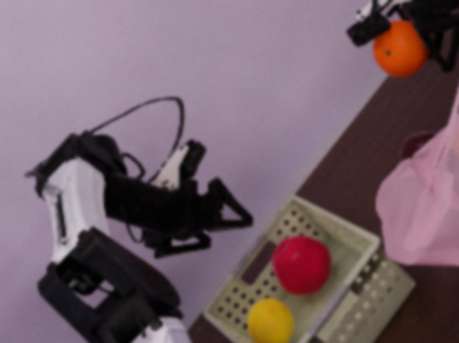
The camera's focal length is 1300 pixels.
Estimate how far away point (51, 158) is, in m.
1.582
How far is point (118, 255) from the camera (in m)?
1.373
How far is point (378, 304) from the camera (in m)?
1.584
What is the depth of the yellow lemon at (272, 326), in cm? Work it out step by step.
Real span ≈ 6.7 cm
Endpoints: (252, 306), (289, 342)
Span in the image = sqrt((289 - 252)^2 + (342 - 306)^2) = 52 px
Depth = focal length * real span / span in the image = 1300 * 6.7 / 52 = 167.5 cm
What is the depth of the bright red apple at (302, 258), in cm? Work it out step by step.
Real span ≈ 8.1 cm
Endpoints: (302, 235), (302, 296)
Span in the image = 296 - 235 = 61 px
Depth = focal length * real span / span in the image = 1300 * 8.1 / 61 = 172.6 cm
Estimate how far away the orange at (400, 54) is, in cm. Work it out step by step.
Real span ≈ 6.5 cm
Endpoints: (386, 31), (413, 74)
Span in the image = sqrt((413 - 386)^2 + (74 - 31)^2) = 51 px
Depth = focal length * real span / span in the image = 1300 * 6.5 / 51 = 165.7 cm
